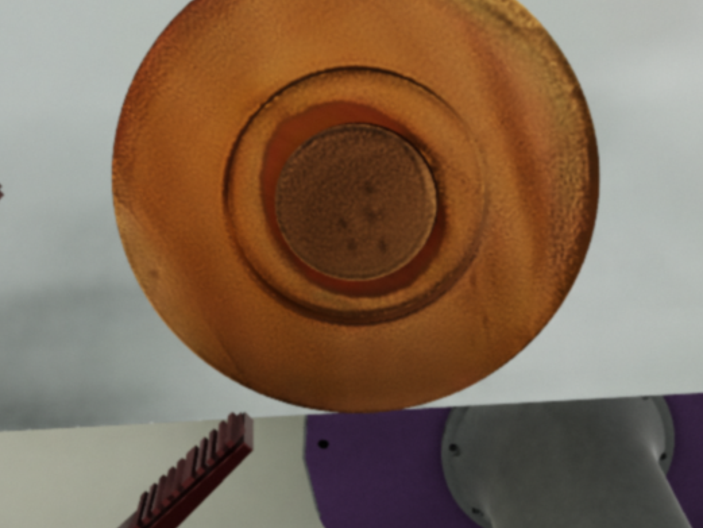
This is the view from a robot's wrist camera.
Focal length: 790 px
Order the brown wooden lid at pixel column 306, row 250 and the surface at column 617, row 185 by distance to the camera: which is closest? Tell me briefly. That would be the brown wooden lid at pixel column 306, row 250.
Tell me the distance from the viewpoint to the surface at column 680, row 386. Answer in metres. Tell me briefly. Roughly 0.337 meters from the viewpoint.
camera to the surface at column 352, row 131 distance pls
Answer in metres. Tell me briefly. I'd say 0.125 meters.
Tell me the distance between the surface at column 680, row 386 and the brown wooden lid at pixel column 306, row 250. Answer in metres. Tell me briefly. That's roughly 0.260 meters.
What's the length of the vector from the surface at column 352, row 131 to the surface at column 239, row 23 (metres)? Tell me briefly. roughly 0.024 meters
